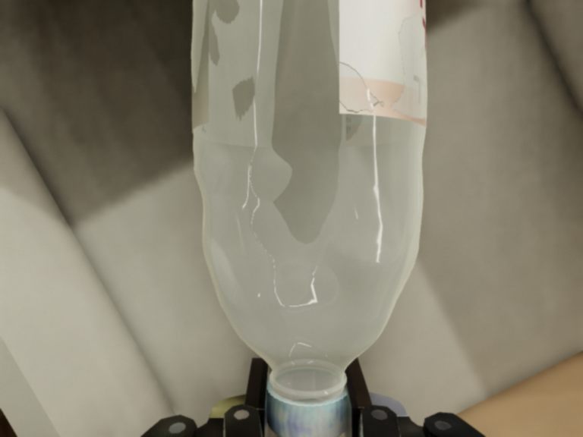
Along the viewing direction, how far away is the clear plastic bottle @ (316, 140)? Answer in cm.
10.8
What's the z-distance of the spot at pixel (269, 436) from the camera? Answer in cm.
19.6
Camera distance of the spot at pixel (420, 334)? Answer in cm.
19.2
Give me the depth of the spot at pixel (433, 283). Answer in cm.
19.1
From the camera, how far is the spot at pixel (550, 4)? Answer in cm.
17.1
Give me the range from the camera to the spot at pixel (461, 17). Answer in cm.
18.3
Find the distance between the spot at pixel (524, 76) and the camera. Answer in cm.
18.4
